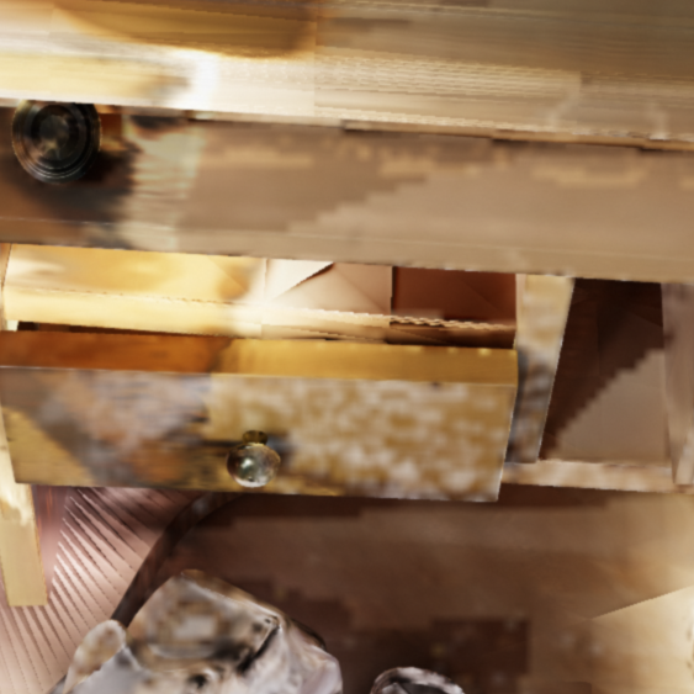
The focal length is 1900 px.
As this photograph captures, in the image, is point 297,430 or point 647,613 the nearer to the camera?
point 297,430

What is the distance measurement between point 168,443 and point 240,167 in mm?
184

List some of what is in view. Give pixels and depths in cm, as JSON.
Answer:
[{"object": "small wooden drawer", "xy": [275, 409], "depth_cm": 73.0}]

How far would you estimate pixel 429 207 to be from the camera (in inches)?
23.56

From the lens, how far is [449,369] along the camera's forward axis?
28.21 inches

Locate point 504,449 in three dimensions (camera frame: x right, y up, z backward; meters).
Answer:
(0.062, -0.040, -0.747)

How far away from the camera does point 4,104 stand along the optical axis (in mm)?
591

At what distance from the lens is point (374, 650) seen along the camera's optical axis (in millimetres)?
912

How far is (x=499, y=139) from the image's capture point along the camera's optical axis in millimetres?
600

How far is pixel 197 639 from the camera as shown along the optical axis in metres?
0.808

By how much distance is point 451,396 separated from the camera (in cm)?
71.9

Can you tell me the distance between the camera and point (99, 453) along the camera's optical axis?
29.88 inches

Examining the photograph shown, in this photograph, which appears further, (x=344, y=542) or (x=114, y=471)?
(x=344, y=542)

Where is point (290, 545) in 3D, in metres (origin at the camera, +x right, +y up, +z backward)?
(-0.028, -0.099, -0.946)

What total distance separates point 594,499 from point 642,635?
79 millimetres

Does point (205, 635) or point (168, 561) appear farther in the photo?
point (168, 561)

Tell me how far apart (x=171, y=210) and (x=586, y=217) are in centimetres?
13.1

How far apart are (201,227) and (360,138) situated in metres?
0.058
